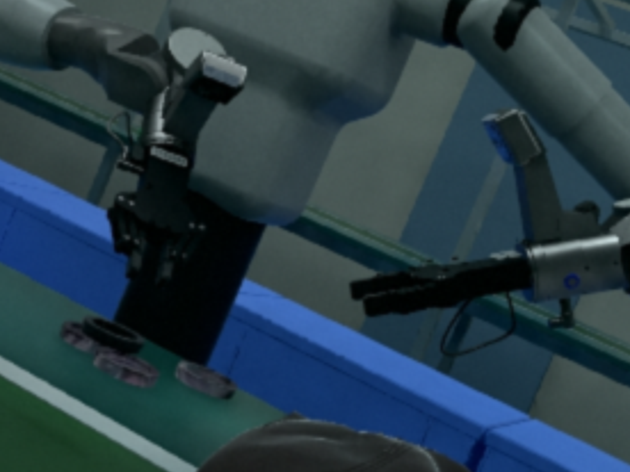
From the camera's viewpoint, is the dark grey ring seen at (x=135, y=340) closer in than the spot at pixel (x=179, y=313)?
Yep
Do you think the spot at pixel (x=236, y=156) or the spot at pixel (x=158, y=106) is closer to the camera?
The spot at pixel (x=158, y=106)
Does the spot at pixel (x=190, y=147) or the spot at pixel (x=213, y=429) sit farther from the camera?
The spot at pixel (x=190, y=147)
